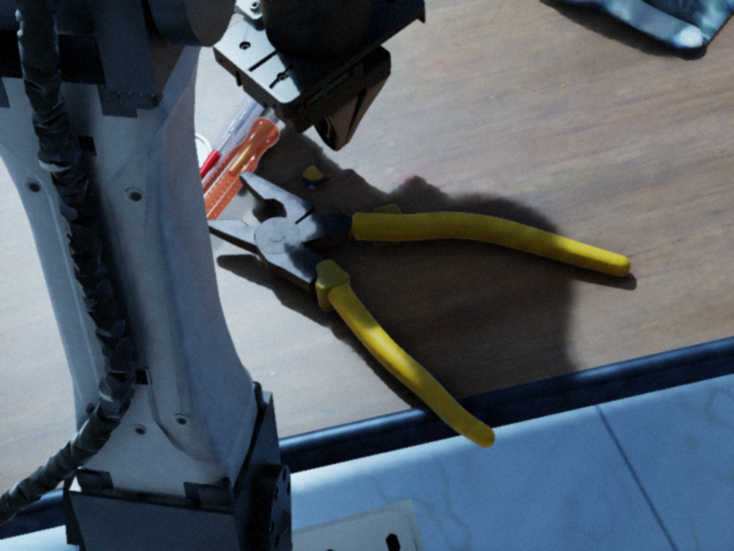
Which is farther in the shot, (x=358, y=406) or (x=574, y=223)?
(x=574, y=223)

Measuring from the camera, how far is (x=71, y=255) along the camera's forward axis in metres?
0.433

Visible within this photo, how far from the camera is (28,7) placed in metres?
0.350

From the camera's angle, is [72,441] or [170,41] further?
[72,441]

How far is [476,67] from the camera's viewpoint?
0.867 m

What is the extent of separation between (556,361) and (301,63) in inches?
8.21

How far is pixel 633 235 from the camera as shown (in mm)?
787

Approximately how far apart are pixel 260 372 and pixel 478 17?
286mm

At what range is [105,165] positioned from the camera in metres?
0.417

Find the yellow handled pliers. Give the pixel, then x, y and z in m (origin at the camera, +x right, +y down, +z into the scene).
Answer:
[292, 260], at (-0.041, -0.008, 0.771)

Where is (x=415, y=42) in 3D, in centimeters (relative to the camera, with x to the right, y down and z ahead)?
(3.1, -14.8, 88.2)

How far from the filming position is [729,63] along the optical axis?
852 millimetres

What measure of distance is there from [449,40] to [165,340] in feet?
1.510

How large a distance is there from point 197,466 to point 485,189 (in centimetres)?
34.9

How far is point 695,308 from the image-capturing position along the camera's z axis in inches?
29.81

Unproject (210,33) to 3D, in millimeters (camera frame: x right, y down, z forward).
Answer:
(-44, -68, 391)

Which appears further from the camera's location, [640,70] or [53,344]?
[640,70]

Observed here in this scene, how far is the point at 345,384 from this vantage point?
0.749 m
